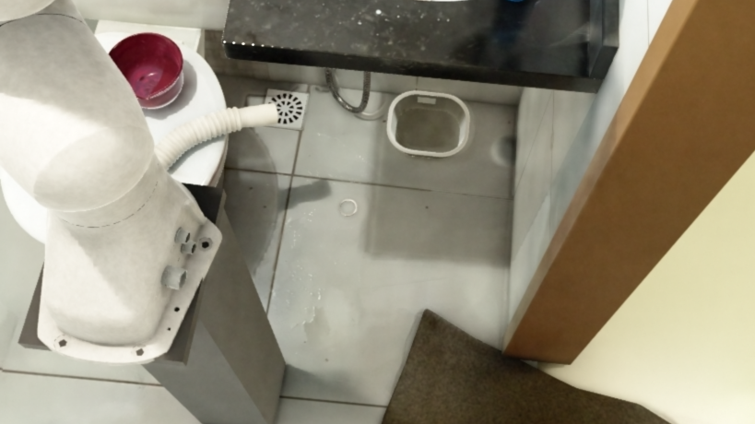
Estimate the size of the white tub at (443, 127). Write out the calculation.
True span ≈ 18.7 cm
Edge pixels: (387, 120), (469, 129)
Apparent span = sqrt((469 - 387)^2 + (129 - 120)^2) = 82 px
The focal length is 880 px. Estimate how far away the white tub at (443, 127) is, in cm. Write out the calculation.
Depth = focal length * true span / apparent span = 880 * 18.7 / 82 = 200.7 cm
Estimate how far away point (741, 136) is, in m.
0.943
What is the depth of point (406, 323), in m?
1.862
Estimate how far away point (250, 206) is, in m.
1.946
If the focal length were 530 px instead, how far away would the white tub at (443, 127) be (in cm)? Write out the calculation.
Depth = focal length * true span / apparent span = 530 * 18.7 / 82 = 120.9 cm
